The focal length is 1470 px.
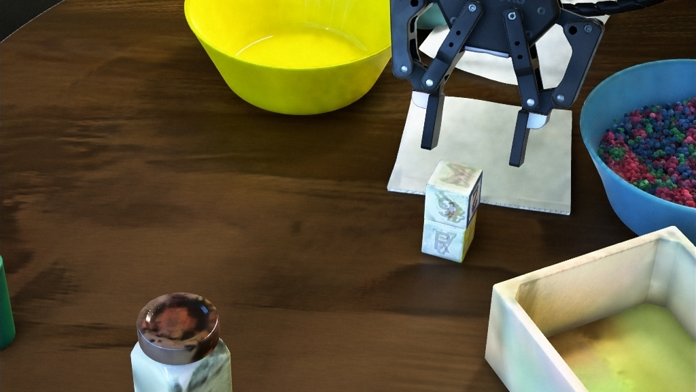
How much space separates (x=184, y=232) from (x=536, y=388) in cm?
28.3

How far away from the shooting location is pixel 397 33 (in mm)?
967

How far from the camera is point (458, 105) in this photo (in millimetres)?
1126

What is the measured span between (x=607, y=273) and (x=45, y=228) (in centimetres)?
38.4

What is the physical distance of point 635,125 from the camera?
1061 mm

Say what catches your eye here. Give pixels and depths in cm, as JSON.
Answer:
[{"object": "toy block", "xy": [463, 190], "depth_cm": 95.8}]

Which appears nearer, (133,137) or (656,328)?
(656,328)

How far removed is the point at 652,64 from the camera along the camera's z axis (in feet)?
3.48

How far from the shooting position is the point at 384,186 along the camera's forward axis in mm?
1056

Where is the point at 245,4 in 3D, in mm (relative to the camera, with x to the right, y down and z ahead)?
(-82, -153, 1178)

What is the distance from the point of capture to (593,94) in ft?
3.38

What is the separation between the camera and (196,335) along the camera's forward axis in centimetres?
78.6

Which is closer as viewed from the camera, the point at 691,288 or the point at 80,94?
the point at 691,288

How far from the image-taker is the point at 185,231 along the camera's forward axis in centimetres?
101.5

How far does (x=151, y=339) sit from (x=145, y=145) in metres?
0.33

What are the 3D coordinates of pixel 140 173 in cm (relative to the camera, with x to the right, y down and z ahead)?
(-15.0, -1.6, 106.3)

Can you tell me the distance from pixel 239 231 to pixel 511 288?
22.1cm

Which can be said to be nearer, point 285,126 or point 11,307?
point 11,307
